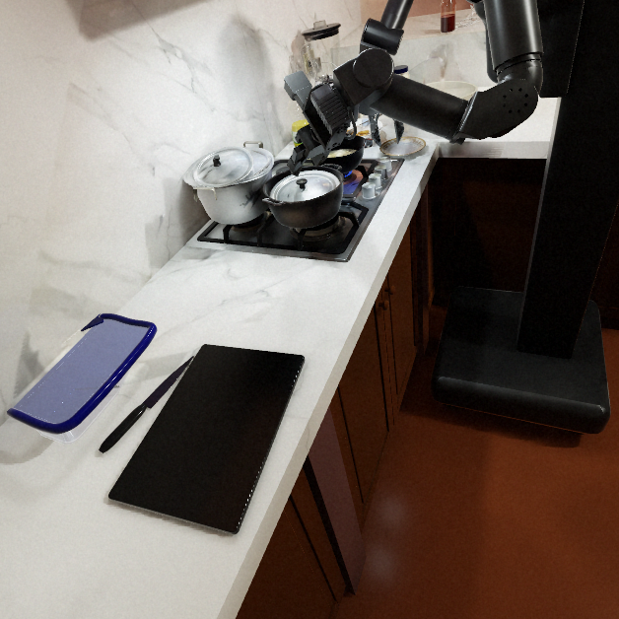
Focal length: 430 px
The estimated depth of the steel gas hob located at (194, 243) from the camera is 124.1 cm.
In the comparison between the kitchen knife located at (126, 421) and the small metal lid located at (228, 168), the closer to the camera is the kitchen knife.
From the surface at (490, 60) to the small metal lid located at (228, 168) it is 69.7 cm.
